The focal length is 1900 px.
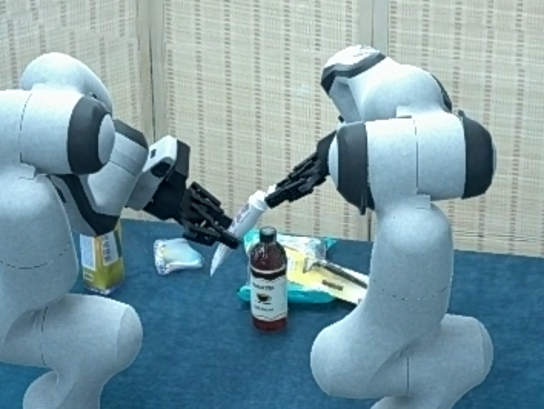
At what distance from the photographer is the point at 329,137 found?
2987 mm

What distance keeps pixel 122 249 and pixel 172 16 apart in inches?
24.06

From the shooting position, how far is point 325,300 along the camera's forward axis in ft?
11.094

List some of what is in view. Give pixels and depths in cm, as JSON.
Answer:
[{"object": "teal plastic pack", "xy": [311, 294], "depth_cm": 337.9}, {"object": "dark bottle", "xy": [269, 257], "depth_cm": 326.0}, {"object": "white tube", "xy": [242, 226], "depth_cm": 308.7}]

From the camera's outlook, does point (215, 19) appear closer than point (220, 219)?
No

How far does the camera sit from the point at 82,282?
348.6 cm

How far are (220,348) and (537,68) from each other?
2.780ft

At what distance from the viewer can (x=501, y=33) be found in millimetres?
3602

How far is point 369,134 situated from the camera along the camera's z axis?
2.447m

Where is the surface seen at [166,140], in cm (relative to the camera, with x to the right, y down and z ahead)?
(-16.8, -10.2, 303.1)

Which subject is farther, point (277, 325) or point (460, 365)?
point (277, 325)

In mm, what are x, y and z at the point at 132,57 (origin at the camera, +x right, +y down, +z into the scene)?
(-283, -299, 3880)

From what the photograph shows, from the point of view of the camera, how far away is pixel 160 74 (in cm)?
391.7

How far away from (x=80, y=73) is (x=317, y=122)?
4.131 ft

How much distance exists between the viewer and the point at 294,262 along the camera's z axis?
11.261 ft

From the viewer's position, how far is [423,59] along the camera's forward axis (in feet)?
12.055

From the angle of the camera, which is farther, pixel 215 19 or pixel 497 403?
pixel 215 19

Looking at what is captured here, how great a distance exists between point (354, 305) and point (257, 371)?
10.32 inches
